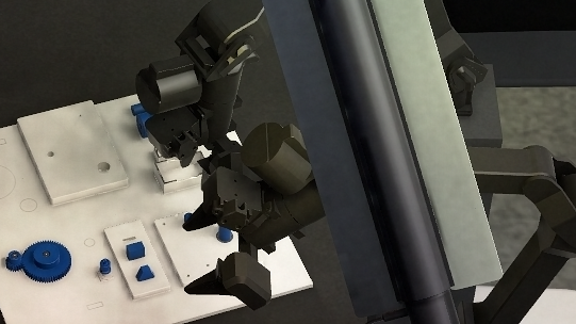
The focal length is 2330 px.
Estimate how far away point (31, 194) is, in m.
3.021
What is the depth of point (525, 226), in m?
4.171
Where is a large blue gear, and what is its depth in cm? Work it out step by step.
Position in the image: (34, 261)
Edges: (23, 261), (71, 261)
Span in the image = 71 - 23 = 48 px
Real span ~ 6.0 cm
Distance = focal length * real span / span in the image = 2330 * 6.0 / 48 = 291.2 cm
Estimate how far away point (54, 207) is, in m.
3.008
